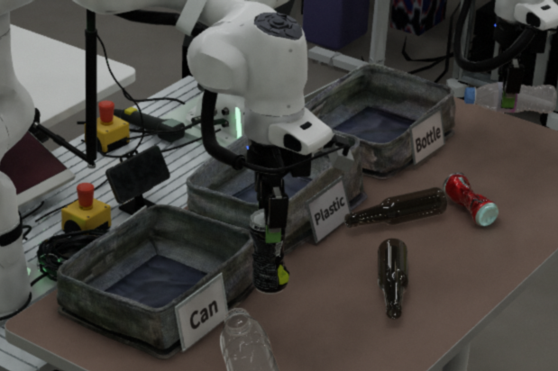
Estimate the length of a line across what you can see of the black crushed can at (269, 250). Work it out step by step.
True size ≈ 4.9 cm
Edges: (253, 252), (283, 249)
Size in the image = √((283 − 253)² + (252 − 249)²) = 30 px
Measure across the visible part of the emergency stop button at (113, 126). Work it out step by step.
True size ≈ 10.5 cm
Edges: (113, 102), (113, 151)
Size in the image = 151 − 102 = 49 px
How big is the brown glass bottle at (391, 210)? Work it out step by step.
True size ≈ 19.8 cm
Edges: (344, 221), (447, 199)
Size in the image = √((447 − 344)² + (221 − 199)²) = 105 px
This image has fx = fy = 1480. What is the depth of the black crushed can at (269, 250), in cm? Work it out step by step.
Distance = focal length × true size / size in the image = 1480 × 4.9 / 30 = 241.7 cm
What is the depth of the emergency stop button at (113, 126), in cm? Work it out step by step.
Distance = focal length × true size / size in the image = 1480 × 10.5 / 49 = 317.1 cm
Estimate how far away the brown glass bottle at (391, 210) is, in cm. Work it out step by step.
Distance = focal length × true size / size in the image = 1480 × 19.8 / 105 = 279.1 cm
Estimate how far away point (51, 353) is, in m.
2.331
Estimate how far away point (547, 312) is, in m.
3.995
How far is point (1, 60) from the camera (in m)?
2.412
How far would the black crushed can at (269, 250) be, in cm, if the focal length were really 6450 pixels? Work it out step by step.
Distance = focal length × true size / size in the image = 6450 × 4.9 / 30 = 1053.5 cm
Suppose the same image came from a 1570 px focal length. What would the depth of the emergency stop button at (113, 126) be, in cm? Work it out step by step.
Distance = focal length × true size / size in the image = 1570 × 10.5 / 49 = 336.4 cm
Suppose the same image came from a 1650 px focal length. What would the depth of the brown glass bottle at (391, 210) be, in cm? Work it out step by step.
Distance = focal length × true size / size in the image = 1650 × 19.8 / 105 = 311.1 cm
